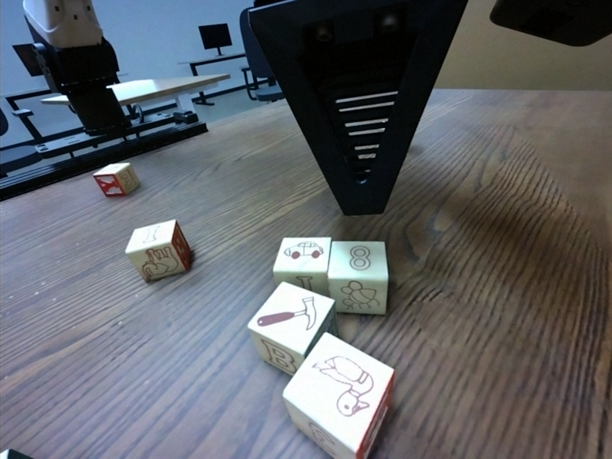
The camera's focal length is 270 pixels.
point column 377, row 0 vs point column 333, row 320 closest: point column 377, row 0
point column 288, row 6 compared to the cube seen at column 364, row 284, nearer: point column 288, row 6
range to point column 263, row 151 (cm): 40
